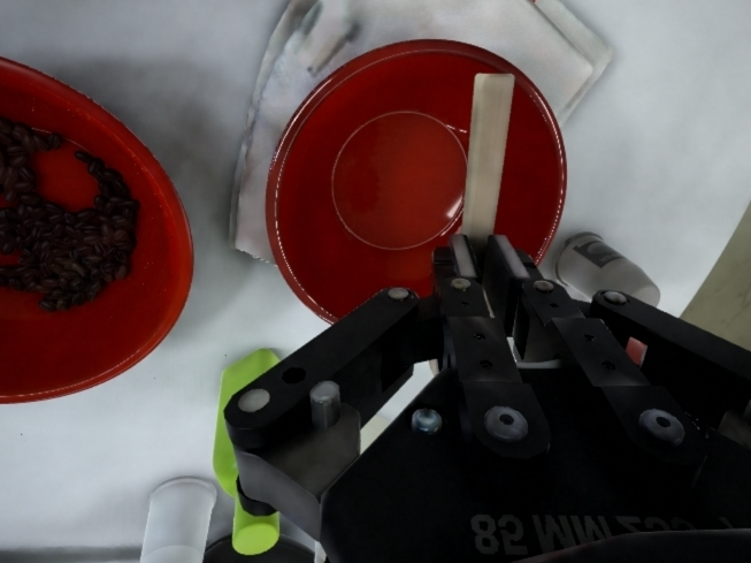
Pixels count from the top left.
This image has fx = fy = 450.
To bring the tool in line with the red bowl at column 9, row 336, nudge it left.
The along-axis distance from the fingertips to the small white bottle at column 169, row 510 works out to 5 centimeters.
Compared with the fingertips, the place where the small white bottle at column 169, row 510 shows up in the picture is lower.
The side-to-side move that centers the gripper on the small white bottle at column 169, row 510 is 19 centimeters to the left.
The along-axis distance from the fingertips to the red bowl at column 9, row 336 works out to 4 centimeters.
